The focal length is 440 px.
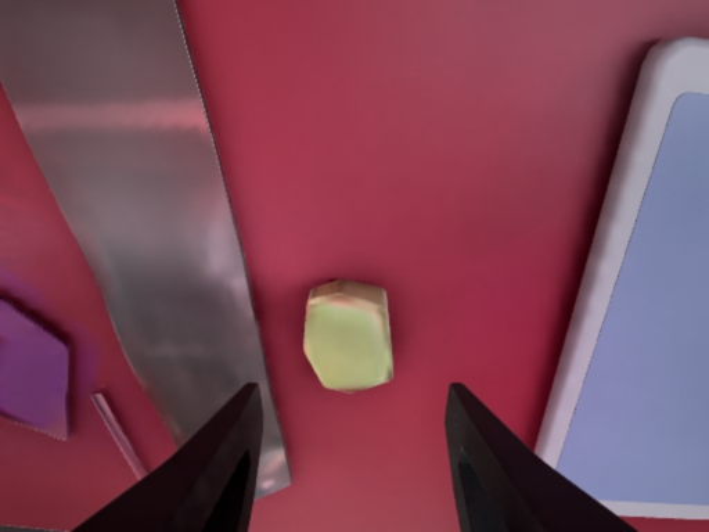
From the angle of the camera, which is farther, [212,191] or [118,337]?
[118,337]

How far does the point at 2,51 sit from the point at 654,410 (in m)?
0.207

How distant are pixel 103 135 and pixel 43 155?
0.017 m

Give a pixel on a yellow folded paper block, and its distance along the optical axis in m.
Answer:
(345, 347), 0.130 m

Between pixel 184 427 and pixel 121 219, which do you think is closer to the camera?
pixel 121 219

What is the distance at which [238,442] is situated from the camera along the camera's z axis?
0.288 ft

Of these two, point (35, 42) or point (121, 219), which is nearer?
point (35, 42)

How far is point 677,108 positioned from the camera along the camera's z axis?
99mm

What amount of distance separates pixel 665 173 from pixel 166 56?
121 millimetres

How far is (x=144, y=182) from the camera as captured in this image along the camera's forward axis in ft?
0.371

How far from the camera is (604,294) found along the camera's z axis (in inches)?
4.81

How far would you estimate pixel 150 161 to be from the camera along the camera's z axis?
0.111 metres

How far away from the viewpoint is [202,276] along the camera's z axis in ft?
0.415

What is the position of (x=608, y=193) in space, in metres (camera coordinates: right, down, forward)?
(0.066, -0.019, 0.113)

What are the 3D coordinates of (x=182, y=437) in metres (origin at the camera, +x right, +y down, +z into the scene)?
(-0.062, 0.062, 0.158)

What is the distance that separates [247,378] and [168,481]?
0.079m

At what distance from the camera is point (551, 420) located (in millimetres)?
147

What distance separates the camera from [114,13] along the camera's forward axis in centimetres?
9.5
